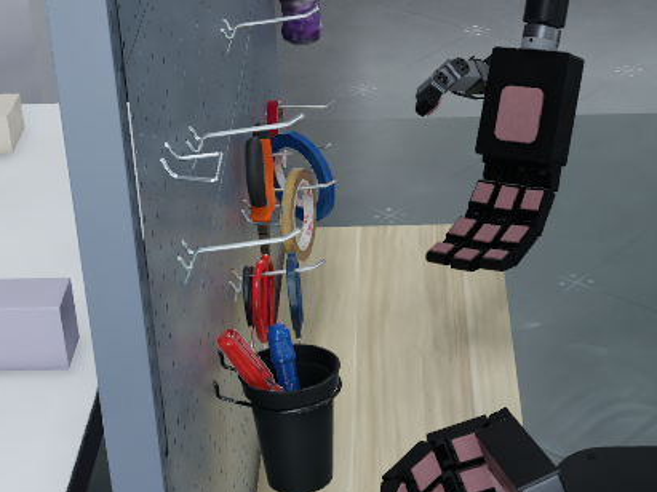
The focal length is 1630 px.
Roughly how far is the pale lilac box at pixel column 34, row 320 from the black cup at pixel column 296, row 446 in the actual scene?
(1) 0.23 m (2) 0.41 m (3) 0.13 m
2
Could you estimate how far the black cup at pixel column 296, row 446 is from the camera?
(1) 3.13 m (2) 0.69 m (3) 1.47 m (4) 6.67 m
3
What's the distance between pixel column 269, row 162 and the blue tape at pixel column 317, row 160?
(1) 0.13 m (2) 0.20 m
2
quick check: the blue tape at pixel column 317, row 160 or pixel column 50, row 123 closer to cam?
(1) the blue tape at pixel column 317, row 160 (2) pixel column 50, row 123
1
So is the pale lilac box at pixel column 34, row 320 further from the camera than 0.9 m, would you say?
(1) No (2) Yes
2
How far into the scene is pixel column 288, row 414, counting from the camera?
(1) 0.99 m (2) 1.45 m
2
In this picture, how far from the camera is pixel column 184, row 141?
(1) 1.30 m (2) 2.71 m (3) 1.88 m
1
